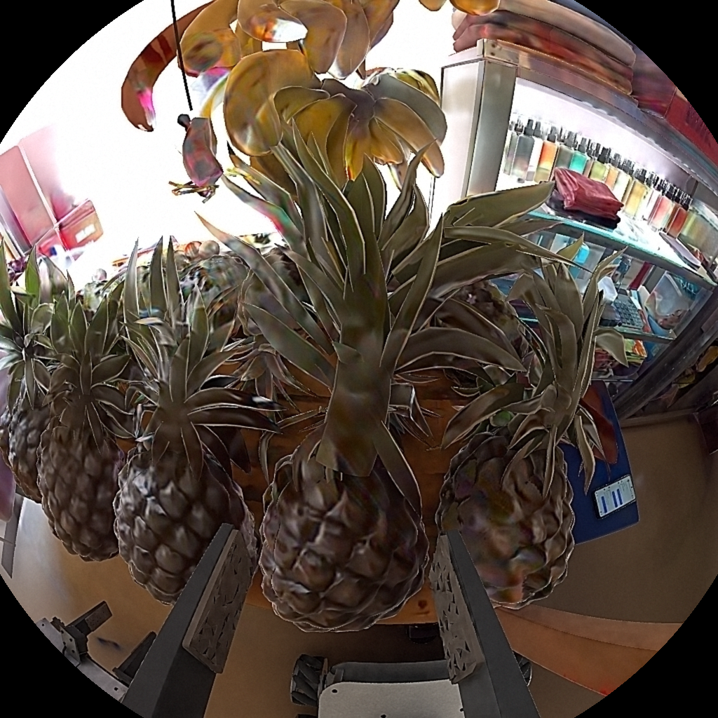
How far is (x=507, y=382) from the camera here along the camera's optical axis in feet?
0.580

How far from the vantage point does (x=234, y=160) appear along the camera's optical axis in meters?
0.143

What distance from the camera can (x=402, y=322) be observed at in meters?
0.122

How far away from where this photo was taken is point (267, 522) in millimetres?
116

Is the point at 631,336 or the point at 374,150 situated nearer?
the point at 374,150

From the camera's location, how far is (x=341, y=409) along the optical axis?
0.127 metres

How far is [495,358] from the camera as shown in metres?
0.132

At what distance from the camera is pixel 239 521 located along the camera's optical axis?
13.1cm

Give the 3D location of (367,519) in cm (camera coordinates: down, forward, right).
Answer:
(7.2, 11.5, 0.4)

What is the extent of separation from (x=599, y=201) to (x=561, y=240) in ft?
1.319

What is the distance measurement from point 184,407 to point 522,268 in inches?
7.39

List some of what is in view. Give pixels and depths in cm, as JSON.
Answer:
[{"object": "pineapple", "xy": [319, 544], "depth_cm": 10.8}]

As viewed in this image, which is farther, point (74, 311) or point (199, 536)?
point (74, 311)

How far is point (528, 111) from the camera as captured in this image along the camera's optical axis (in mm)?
425

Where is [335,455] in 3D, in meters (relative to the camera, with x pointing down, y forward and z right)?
(0.042, 0.122, -0.010)

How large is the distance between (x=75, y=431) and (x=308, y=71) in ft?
1.059

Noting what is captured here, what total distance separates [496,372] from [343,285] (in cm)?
13.4

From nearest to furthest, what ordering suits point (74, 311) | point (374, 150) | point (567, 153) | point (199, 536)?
point (199, 536)
point (74, 311)
point (374, 150)
point (567, 153)
